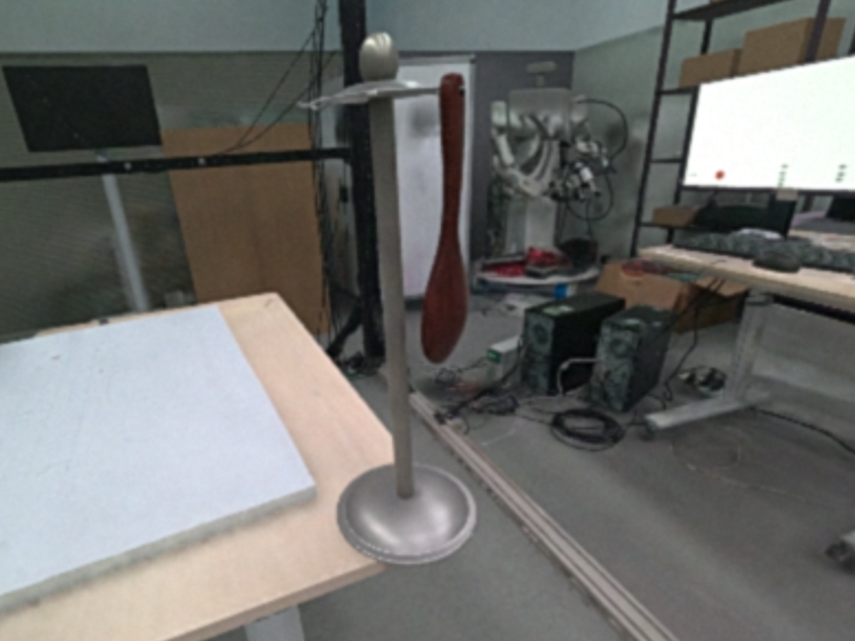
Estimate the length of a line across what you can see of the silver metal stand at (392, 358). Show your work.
True size: about 44.2 cm
Endpoints: (363, 44), (412, 565)
Apparent size = sqrt((412 - 363)^2 + (565 - 44)^2) = 523 px
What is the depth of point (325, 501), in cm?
51.5
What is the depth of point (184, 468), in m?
0.554
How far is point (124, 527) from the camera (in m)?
0.470
